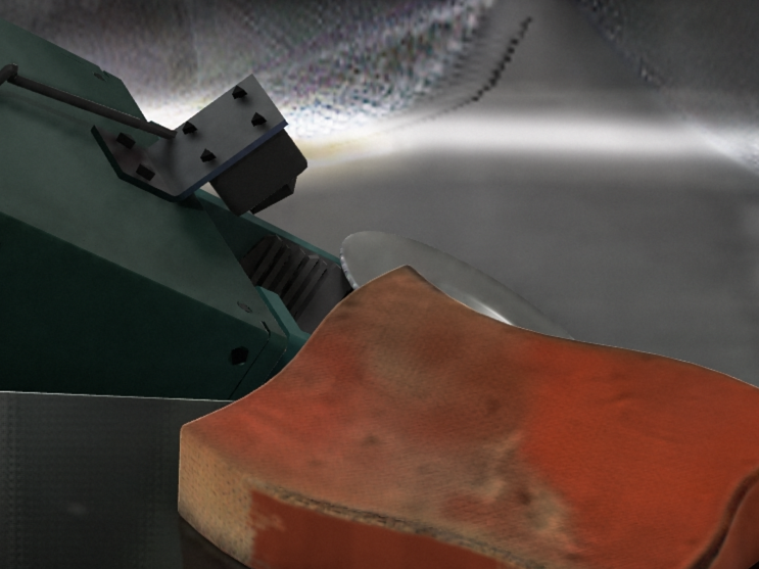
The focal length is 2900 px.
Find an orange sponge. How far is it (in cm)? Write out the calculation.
Location: (569, 443)
Endpoints: (252, 391), (753, 564)
Apparent size = sqrt((753 - 252)^2 + (564 - 391)^2) = 530 px
Real size: about 10.7 cm
Distance = focal length * real size / apparent size = 2900 * 10.7 / 530 = 58.5 cm
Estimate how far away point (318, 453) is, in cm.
57.5
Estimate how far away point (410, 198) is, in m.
0.94
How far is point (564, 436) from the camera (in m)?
0.58
